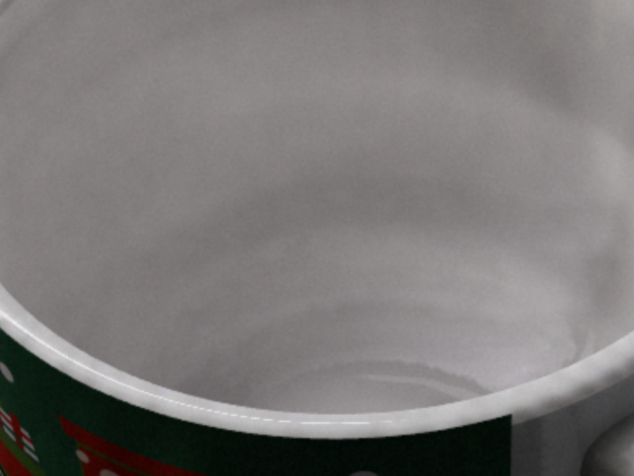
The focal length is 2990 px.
How much is the distance from pixel (19, 59) to pixel (557, 245) in inches? Format: JSON
Answer:
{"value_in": 3.9}
Is pixel (19, 59) nearer than 40 inches to the camera or not? Format: JSON
Answer:
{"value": true}
Quick one: depth of pixel (286, 7) in inches? Format: JSON
Answer:
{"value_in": 18.6}
Say the depth of pixel (13, 291). Report lengths in inches. Format: JSON
Answer:
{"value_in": 17.9}
How far is pixel (403, 245) from me, looking through this camera in inches? Format: JSON
Answer:
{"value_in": 19.5}
Need depth of pixel (448, 127) from the camera. Report lengths in inches. Format: JSON
Answer:
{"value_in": 19.2}
Report the point-to-point distance between pixel (19, 245) and pixel (448, 127). Report lengths in inches. Format: JSON
Answer:
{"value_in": 3.0}
